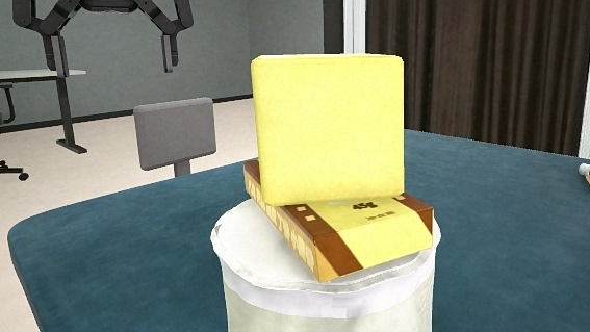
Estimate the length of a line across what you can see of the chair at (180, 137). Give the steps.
Actual size: about 25.1 cm
Edges: (137, 143), (215, 134)
Apparent size = sqrt((215 - 137)^2 + (143 - 134)^2) = 79 px
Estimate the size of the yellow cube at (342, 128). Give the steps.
Actual size: about 7.0 cm
Edges: (256, 131), (403, 127)
Apparent size = sqrt((403 - 256)^2 + (131 - 127)^2) = 147 px
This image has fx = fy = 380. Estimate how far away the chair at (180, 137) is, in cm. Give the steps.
Distance from the camera = focal length * actual size / apparent size = 380 * 25.1 / 79 = 120.7 cm
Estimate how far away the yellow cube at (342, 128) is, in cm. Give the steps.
Distance from the camera = focal length * actual size / apparent size = 380 * 7.0 / 147 = 18.1 cm
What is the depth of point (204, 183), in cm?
56.0
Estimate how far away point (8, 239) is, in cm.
40.9
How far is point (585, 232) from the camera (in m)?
0.400
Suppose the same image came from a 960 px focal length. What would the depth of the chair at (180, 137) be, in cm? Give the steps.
Distance from the camera = focal length * actual size / apparent size = 960 * 25.1 / 79 = 305.0 cm
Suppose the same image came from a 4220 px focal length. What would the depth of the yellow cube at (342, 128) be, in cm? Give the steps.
Distance from the camera = focal length * actual size / apparent size = 4220 * 7.0 / 147 = 201.0 cm
